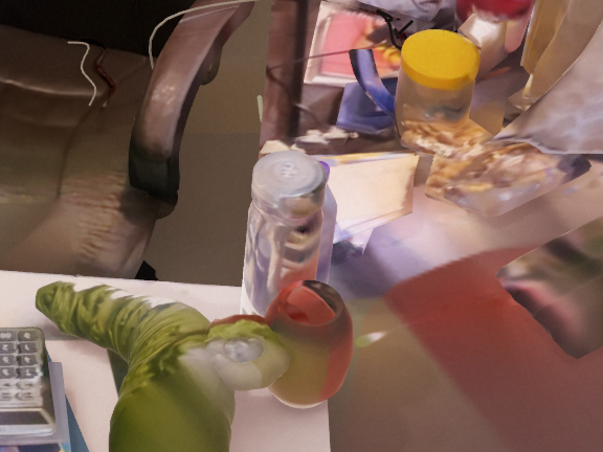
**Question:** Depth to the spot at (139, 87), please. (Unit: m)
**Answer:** Maybe 2.65m.

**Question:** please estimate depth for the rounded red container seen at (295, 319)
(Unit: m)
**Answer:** 1.93m.

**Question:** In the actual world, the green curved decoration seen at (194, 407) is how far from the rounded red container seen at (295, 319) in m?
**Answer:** It comes to 0.22m.

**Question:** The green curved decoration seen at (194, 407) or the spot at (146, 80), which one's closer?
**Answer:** The green curved decoration seen at (194, 407) is closest.

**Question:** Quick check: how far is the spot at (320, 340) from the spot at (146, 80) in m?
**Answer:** Just about 0.94m.

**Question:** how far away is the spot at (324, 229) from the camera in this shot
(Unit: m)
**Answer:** Depth: 2.01m.

